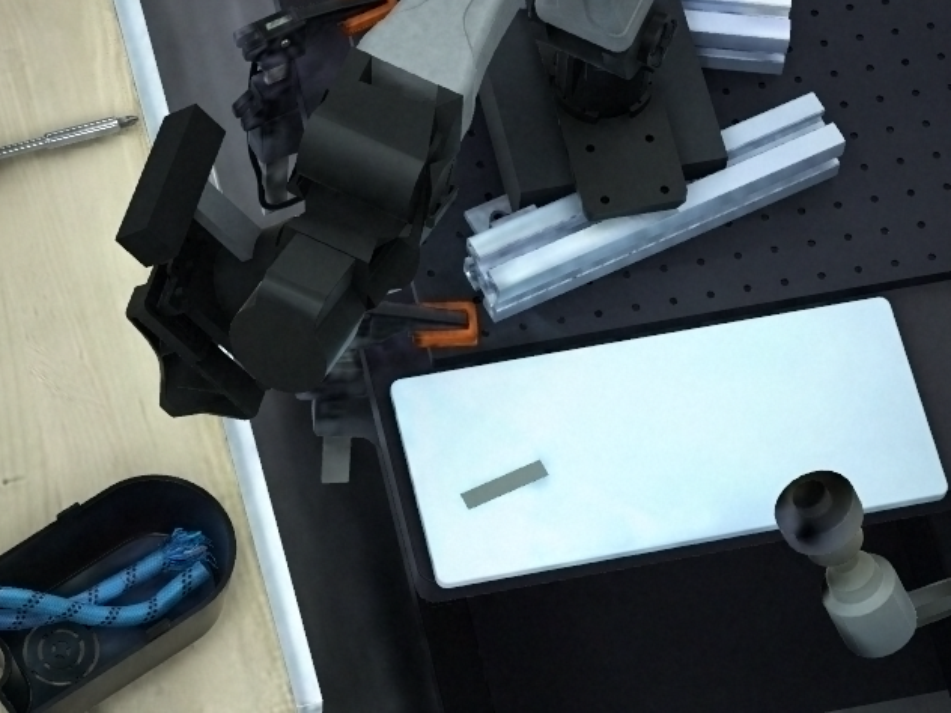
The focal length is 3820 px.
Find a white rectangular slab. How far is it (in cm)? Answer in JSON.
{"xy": [542, 452], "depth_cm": 246.0}
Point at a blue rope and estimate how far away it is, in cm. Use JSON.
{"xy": [155, 606], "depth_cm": 224.5}
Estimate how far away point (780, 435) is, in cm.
247.2
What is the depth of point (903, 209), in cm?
255.5
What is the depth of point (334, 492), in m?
3.259
